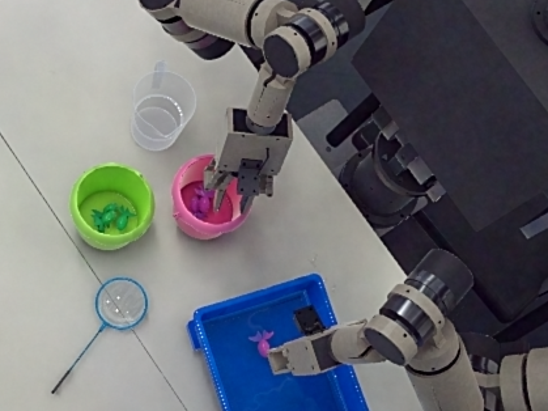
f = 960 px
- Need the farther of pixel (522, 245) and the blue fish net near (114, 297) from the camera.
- Pixel (522, 245) sits farther back.
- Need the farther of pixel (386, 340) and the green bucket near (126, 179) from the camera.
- The green bucket near (126, 179) sits farther back.
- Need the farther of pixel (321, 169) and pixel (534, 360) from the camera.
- Pixel (321, 169) sits farther back.
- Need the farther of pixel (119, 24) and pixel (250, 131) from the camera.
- Pixel (119, 24) sits farther back.
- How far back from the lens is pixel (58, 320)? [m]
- Looks like 1.35 m.
